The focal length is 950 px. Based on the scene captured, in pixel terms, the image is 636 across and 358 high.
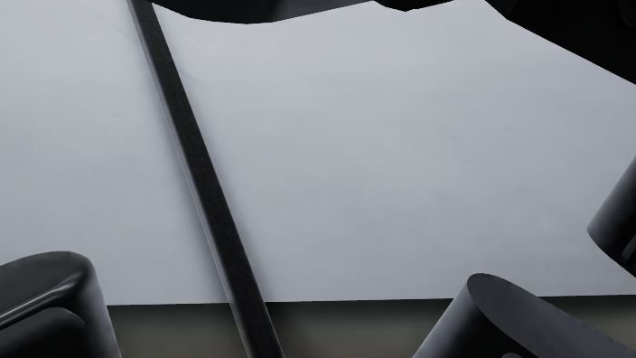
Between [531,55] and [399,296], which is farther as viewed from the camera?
[531,55]

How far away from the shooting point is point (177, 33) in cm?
25.2

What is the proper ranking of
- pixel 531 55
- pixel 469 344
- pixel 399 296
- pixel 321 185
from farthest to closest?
pixel 531 55, pixel 321 185, pixel 399 296, pixel 469 344

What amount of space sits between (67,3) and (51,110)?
0.07 metres

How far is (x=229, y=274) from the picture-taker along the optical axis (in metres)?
0.15

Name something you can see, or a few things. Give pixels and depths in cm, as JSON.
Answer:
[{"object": "black chopstick", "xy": [224, 238], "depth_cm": 15.8}]

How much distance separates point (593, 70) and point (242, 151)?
0.304 ft

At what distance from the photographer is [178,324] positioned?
154 millimetres

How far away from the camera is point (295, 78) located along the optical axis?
0.747 ft

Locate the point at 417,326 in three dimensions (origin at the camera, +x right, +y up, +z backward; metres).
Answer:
(0.016, -0.024, -0.157)

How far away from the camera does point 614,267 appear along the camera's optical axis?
0.16 m

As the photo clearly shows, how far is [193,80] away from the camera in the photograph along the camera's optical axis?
226 millimetres

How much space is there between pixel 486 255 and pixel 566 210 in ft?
0.07

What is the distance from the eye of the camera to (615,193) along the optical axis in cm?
10.6

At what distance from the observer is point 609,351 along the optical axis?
10.0 centimetres

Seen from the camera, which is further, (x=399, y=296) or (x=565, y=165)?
(x=565, y=165)

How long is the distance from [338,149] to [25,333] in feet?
0.38

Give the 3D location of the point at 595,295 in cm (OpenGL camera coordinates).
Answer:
(4.5, -1.9, -15.6)
